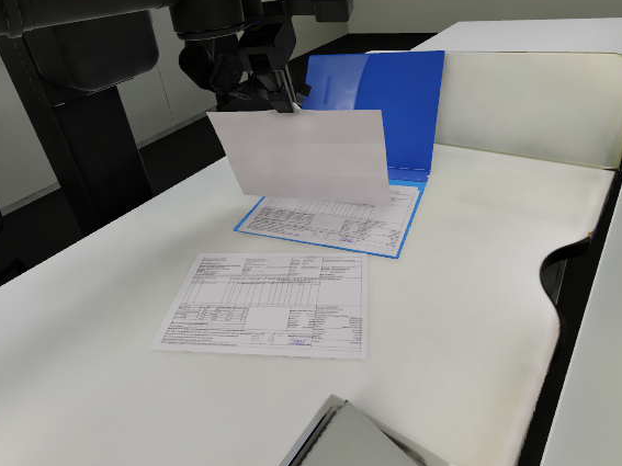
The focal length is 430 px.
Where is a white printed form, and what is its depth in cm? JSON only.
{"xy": [323, 140], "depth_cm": 70.9}
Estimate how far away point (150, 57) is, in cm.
79.0
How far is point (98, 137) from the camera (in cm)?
94.6
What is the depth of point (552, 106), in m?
0.84
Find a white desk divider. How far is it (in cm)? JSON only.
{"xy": [577, 94], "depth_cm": 80.9}
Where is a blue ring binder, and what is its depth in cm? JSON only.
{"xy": [366, 78], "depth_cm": 98.5}
